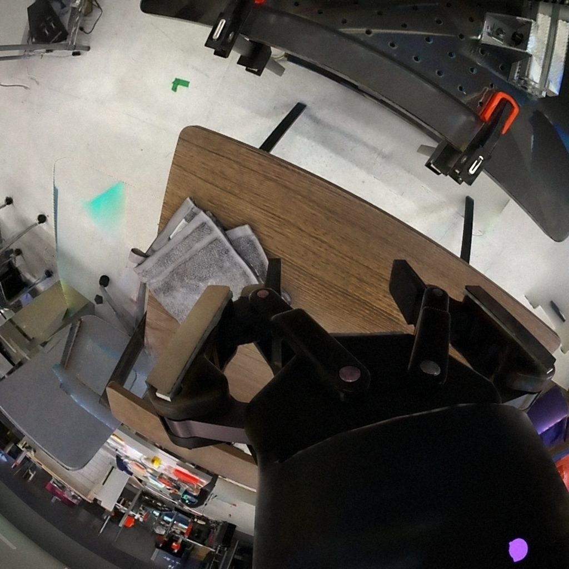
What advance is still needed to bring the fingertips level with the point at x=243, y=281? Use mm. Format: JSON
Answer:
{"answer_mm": 163}
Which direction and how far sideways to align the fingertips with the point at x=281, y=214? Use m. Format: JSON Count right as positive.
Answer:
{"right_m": -0.035}
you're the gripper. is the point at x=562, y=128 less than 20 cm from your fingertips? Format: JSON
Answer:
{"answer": false}
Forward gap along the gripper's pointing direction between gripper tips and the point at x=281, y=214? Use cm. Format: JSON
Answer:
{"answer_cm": 16.8}
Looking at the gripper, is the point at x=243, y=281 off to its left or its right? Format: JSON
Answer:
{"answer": "left"}
